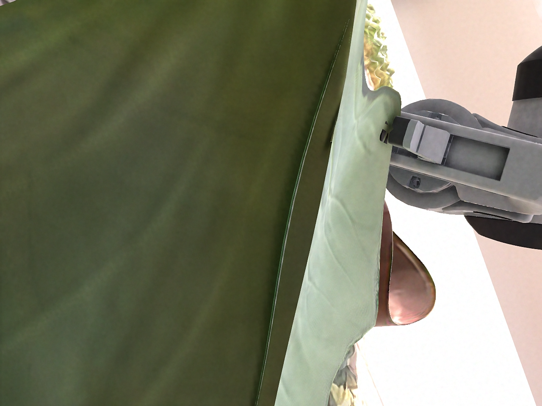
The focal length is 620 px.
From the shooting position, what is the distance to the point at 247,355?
0.677 ft

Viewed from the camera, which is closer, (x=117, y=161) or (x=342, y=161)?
(x=117, y=161)

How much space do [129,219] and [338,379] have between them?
55.60 inches

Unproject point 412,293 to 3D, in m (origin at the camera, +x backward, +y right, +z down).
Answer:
(-1.733, 0.394, 0.252)

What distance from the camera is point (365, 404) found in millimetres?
1701

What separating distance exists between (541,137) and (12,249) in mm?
430

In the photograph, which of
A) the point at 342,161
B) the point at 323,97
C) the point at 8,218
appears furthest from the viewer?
the point at 342,161

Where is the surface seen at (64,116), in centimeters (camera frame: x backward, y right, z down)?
(-19.9, -6.6, -2.8)

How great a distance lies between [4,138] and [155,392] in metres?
0.099

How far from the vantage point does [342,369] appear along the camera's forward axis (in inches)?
62.44

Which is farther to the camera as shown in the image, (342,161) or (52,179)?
(342,161)

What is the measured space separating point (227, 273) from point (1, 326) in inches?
3.37

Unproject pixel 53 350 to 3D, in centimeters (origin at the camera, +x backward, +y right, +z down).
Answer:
(-21.6, -7.6, 5.1)

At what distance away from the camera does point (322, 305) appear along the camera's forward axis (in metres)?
0.346

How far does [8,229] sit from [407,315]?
5.059 ft

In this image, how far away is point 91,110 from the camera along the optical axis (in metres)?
0.198

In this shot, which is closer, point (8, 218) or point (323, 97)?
point (323, 97)

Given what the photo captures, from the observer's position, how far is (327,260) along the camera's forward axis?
1.175 feet

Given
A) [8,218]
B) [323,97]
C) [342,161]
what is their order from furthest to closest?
1. [342,161]
2. [8,218]
3. [323,97]

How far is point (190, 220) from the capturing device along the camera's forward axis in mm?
201

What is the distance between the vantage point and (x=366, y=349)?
6.330ft

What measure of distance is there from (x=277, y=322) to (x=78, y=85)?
99 mm

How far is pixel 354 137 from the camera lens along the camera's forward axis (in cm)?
33.4
